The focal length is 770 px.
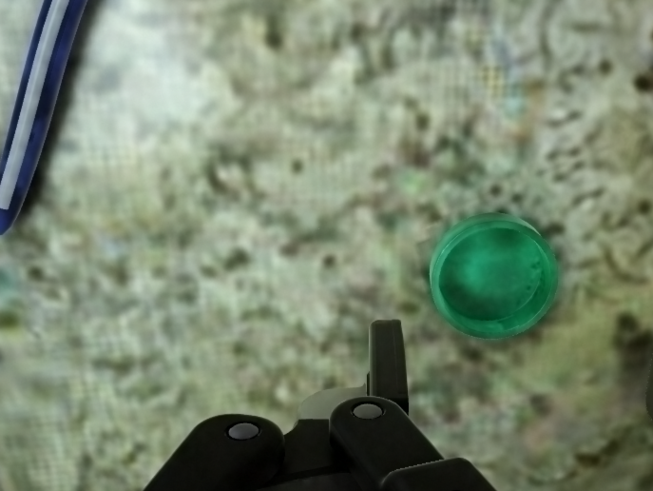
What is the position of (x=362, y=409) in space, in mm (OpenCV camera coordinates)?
(6, 25, 117)

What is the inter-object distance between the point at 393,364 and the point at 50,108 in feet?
0.37

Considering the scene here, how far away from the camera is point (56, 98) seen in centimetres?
19.7

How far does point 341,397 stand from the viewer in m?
0.13

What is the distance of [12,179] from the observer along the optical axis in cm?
19.7

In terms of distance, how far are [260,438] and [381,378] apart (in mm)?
30

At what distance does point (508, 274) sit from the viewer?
209mm

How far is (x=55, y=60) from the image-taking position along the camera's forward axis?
0.19 metres

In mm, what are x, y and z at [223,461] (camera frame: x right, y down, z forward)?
(-14, 30, 106)

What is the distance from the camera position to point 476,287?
211mm

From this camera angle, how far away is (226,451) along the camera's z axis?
4.27 inches

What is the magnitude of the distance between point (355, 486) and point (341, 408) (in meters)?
0.01

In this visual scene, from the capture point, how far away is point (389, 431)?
11.2 cm

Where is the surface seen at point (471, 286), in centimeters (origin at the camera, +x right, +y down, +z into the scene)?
(4.0, 1.1, 21.1)

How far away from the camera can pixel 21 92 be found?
191 mm

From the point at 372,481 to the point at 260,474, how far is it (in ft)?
0.05
